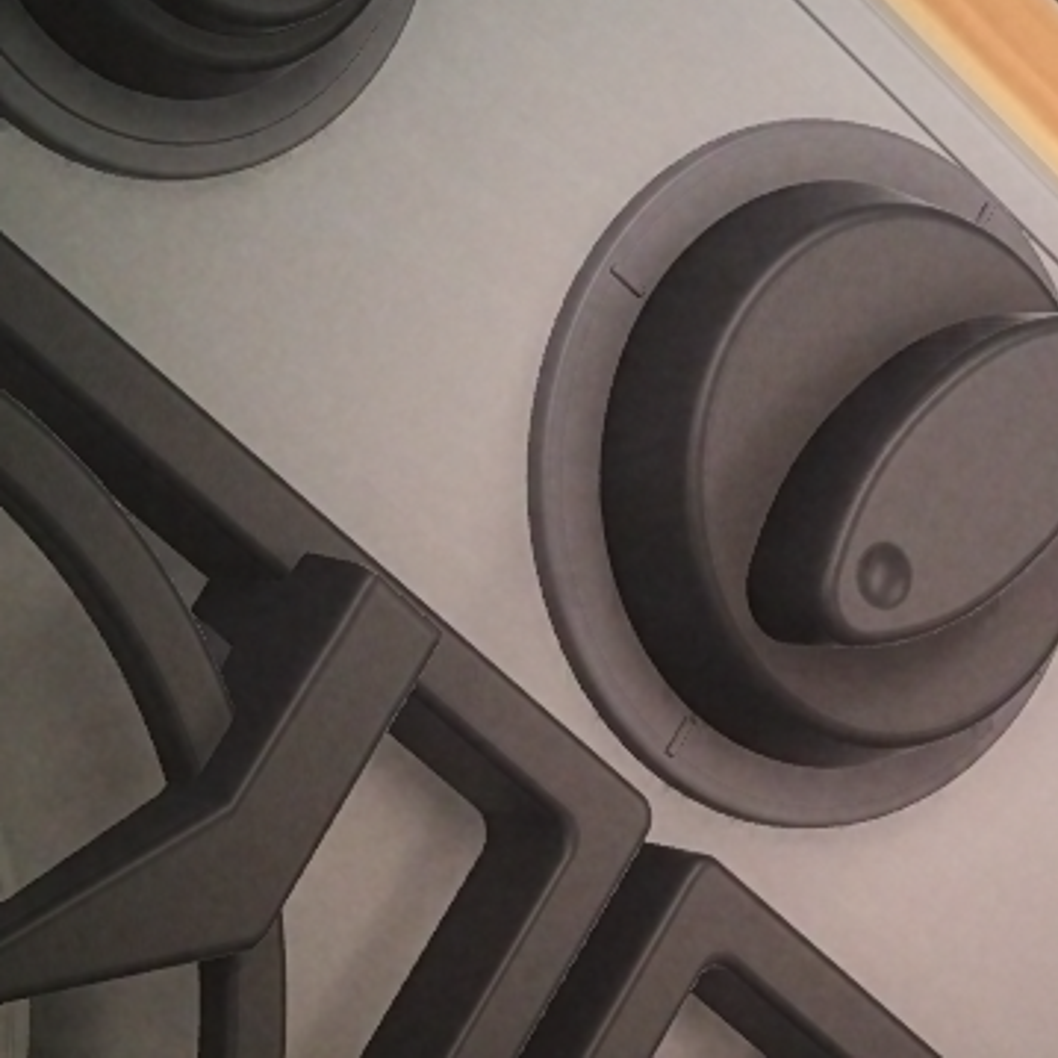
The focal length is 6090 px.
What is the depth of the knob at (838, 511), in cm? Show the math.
Actual size: about 4.7 cm
Endpoints: (758, 754), (940, 209)
Size in pixels = sqrt((940 - 758)^2 + (754 - 209)^2) = 575 px
Depth = focal length * actual size / size in pixels = 6090 * 4.7 / 575 = 49.8 cm
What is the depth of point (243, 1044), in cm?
45.1
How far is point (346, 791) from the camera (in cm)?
45.0
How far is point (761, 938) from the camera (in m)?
0.487
